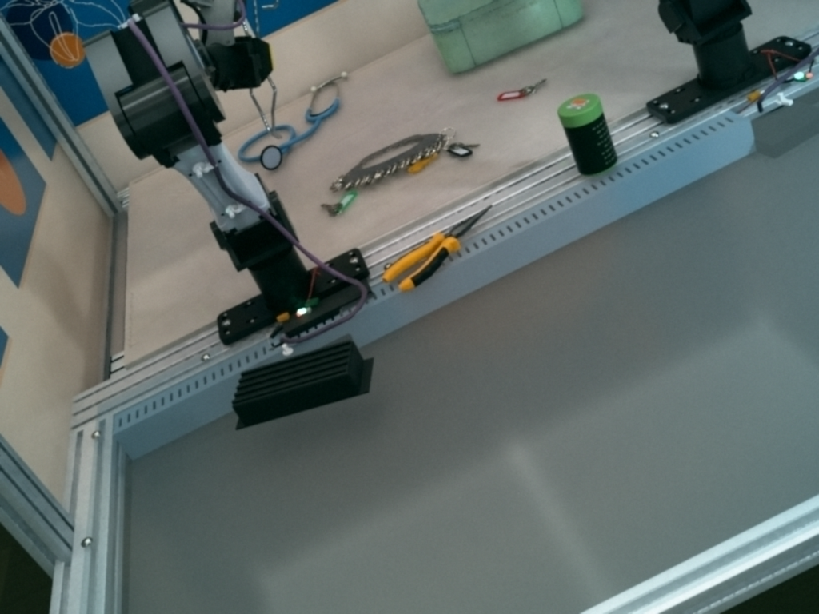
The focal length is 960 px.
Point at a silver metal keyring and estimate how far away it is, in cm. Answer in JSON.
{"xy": [390, 163], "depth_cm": 140.4}
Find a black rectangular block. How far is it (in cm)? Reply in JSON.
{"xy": [295, 375], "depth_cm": 99.2}
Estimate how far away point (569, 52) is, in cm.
150.5
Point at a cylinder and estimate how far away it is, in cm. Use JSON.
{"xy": [579, 129], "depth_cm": 111.3}
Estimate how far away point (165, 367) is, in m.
1.202
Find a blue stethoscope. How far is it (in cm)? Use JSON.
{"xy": [273, 157], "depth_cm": 158.7}
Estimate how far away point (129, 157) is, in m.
1.862
